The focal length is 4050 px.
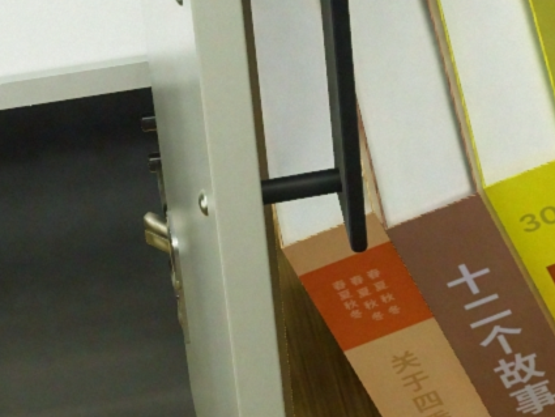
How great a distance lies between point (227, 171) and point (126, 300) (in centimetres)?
50.5

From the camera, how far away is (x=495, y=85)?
1625 millimetres

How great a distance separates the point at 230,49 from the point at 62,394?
0.523 m

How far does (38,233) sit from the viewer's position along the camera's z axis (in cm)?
177.3

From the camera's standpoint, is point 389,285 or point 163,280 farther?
point 163,280

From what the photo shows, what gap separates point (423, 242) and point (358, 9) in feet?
0.412

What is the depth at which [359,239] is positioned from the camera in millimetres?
1302

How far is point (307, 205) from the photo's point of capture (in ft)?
5.219

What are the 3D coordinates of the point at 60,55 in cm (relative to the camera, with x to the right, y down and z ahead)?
(-8.3, -5.9, 155.7)

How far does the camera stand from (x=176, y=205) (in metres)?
1.517

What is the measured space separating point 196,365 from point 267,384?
0.277 metres

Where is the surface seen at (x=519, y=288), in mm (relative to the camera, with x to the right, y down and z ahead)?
(96, 32, 1614)

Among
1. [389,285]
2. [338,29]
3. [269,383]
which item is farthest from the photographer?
[389,285]

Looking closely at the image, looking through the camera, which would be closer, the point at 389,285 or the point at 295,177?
the point at 295,177

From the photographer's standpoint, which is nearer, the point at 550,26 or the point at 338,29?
the point at 338,29

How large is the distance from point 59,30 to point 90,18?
1.3 cm

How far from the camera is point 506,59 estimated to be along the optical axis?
1632 mm

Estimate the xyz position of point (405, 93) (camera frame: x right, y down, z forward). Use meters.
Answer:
(0.051, -0.046, 1.625)

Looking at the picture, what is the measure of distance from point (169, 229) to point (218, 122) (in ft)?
1.160

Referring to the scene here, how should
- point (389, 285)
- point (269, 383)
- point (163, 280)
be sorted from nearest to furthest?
point (269, 383)
point (389, 285)
point (163, 280)

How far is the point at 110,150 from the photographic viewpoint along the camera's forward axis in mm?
1805

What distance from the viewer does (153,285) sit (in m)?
1.746

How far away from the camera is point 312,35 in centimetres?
165.0
